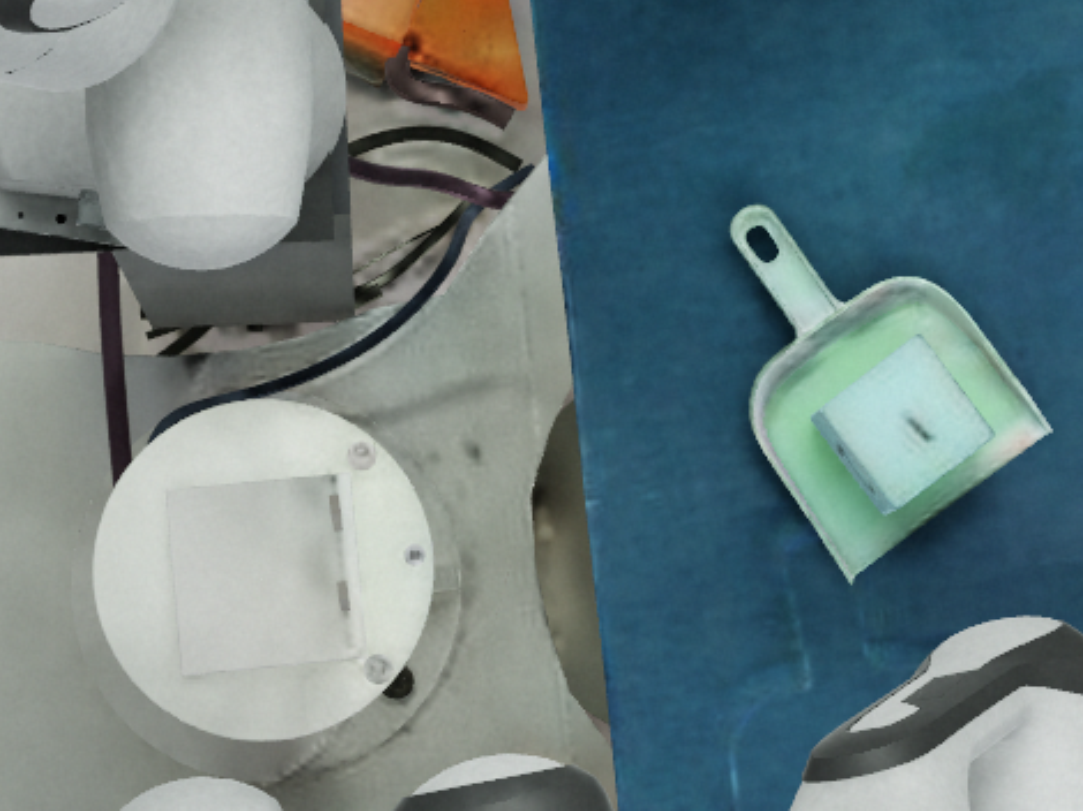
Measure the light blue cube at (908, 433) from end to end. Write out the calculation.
Physical span ≈ 6.8 cm
Opposite edges: (864, 374), (940, 476)
Span in the image = √((940 − 864)² + (476 − 374)²) = 127 px
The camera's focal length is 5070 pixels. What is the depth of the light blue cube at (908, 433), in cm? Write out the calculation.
Distance = focal length × physical span / span in the image = 5070 × 6.8 / 127 = 271.5 cm
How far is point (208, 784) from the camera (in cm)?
240.9
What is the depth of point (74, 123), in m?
2.702
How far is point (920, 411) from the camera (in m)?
2.728
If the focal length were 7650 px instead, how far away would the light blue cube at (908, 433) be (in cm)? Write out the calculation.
Distance = focal length × physical span / span in the image = 7650 × 6.8 / 127 = 409.6 cm
